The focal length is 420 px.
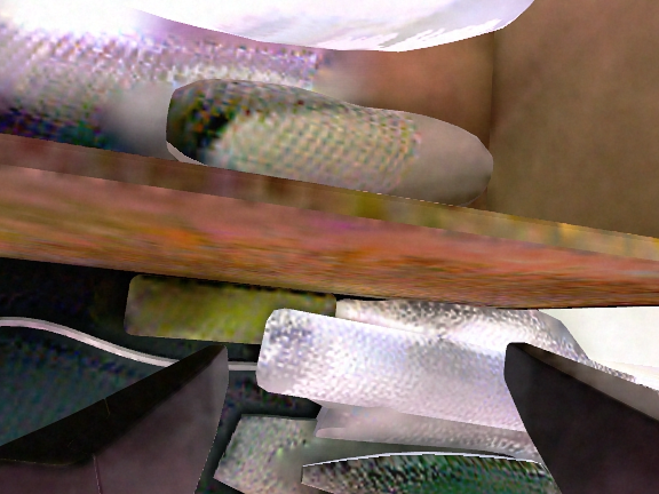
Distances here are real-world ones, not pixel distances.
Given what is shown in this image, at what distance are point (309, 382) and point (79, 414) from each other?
0.236 ft

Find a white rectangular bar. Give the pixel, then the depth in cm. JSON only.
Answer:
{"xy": [356, 366], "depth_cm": 13.0}

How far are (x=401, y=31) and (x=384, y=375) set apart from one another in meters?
0.11

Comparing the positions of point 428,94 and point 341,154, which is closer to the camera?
point 341,154

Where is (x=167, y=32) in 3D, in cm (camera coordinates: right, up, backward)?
(-5.7, 7.6, -14.9)

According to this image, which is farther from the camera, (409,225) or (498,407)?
(498,407)

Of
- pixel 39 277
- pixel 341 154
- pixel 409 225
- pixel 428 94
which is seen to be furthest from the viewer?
pixel 428 94

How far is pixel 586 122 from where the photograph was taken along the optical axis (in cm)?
12.0

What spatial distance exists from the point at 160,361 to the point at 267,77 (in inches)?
4.17

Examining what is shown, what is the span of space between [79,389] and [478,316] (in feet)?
0.44

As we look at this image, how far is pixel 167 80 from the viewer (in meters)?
0.15

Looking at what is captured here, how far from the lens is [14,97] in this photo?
13.7 cm

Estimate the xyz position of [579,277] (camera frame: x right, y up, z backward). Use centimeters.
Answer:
(3.7, -0.4, -6.2)

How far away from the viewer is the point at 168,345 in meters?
0.14

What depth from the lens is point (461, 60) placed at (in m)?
0.17

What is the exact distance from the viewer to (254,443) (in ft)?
0.45

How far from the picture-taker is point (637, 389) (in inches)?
2.92

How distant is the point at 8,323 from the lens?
0.13 m
